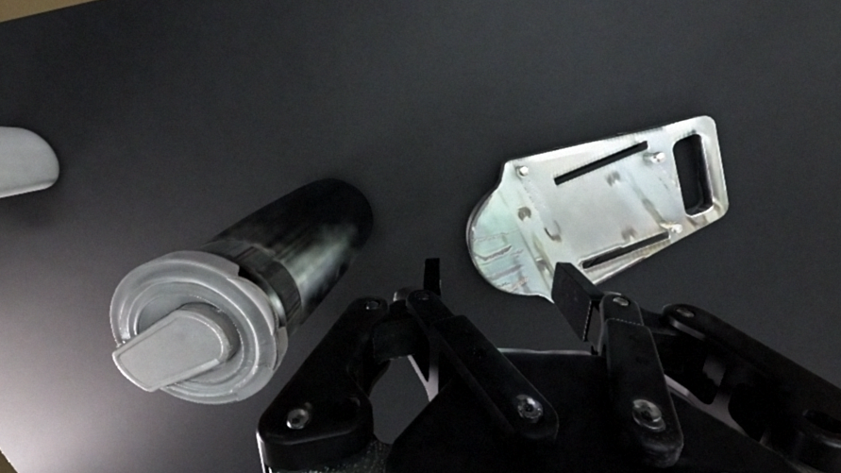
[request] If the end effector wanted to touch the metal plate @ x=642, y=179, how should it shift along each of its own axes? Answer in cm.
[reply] 19.2 cm to the right; 2.2 cm up; 19.1 cm forward
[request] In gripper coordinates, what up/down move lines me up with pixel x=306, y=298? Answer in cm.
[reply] 3.1 cm down
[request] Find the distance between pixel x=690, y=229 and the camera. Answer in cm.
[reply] 35.6 cm
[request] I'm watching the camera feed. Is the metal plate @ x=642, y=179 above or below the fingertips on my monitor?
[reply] above
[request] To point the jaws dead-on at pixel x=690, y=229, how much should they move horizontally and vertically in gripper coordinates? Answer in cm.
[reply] 25.7 cm to the right; 3.4 cm down
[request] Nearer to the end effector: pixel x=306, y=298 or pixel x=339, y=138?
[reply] pixel x=306, y=298
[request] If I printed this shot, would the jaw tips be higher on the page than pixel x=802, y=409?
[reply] yes
